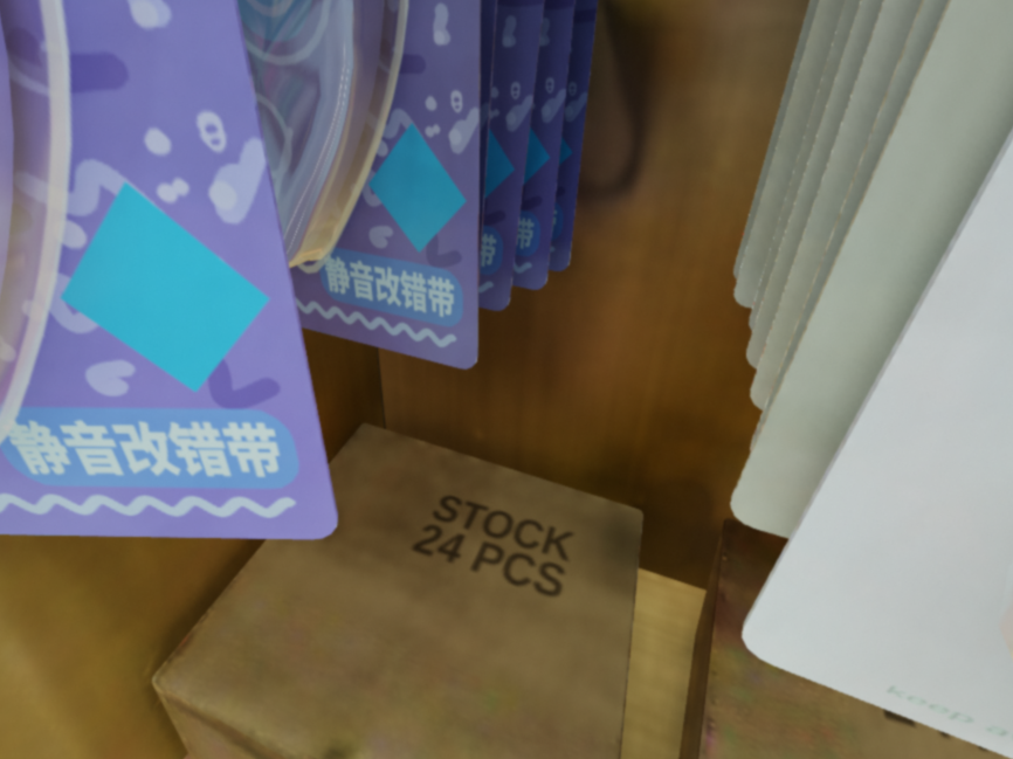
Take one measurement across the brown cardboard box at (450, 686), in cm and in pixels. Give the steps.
True span ≈ 15.3 cm
Opposite edges: (207, 610), (622, 741)
Span in the image = √((622 - 207)² + (741 - 610)²) = 435 px
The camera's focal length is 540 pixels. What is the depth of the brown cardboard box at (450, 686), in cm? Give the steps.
Depth = focal length · true span / span in the image = 540 · 15.3 / 435 = 19.0 cm
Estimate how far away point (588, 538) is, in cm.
24.1
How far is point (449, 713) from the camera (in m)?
0.178
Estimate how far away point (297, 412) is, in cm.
7.0
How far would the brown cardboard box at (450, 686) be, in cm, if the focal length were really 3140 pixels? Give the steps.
Depth = focal length · true span / span in the image = 3140 · 15.3 / 435 = 110.4 cm
